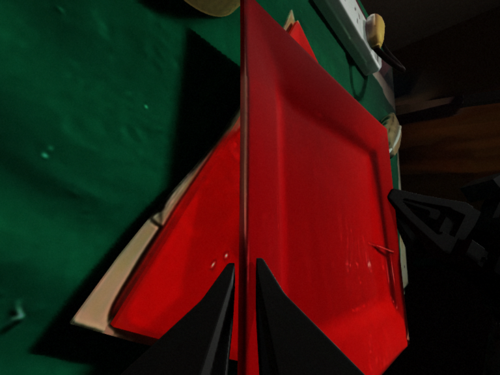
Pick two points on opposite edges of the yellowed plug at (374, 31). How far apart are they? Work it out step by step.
Actual span ≈ 2.5 cm
Opposite edges: (365, 31), (384, 31)
Span in pixels = 384 − 365 = 19 px
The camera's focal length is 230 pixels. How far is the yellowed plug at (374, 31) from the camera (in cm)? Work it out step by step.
Depth = focal length × actual span ÷ span in pixels = 230 × 2.5 ÷ 19 = 30.3 cm
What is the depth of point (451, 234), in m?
0.250
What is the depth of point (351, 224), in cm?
21.8
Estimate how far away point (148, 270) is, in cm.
9.8
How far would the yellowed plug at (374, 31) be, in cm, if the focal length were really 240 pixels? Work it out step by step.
Depth = focal length × actual span ÷ span in pixels = 240 × 2.5 ÷ 19 = 31.6 cm
